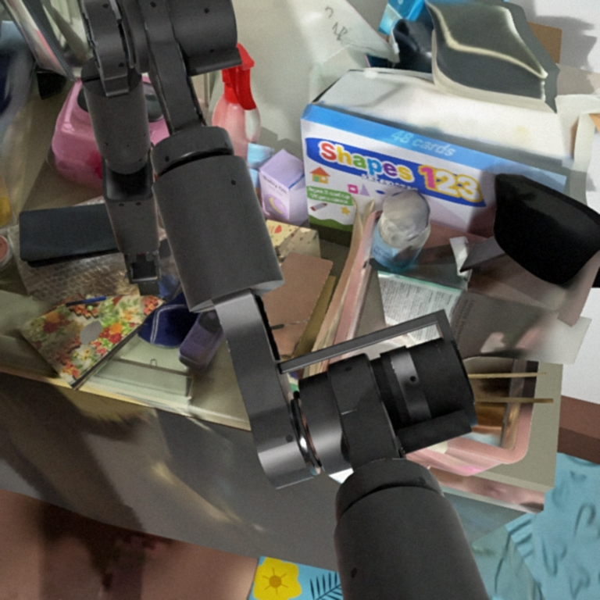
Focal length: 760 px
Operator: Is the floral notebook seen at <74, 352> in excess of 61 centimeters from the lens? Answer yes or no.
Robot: yes
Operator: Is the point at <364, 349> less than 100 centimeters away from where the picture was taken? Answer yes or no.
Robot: yes
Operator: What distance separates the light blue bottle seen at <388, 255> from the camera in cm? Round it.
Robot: 84
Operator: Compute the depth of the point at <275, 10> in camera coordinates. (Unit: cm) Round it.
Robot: 90
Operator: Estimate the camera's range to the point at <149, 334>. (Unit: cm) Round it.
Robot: 90
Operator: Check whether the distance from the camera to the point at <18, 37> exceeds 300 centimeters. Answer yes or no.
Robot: no
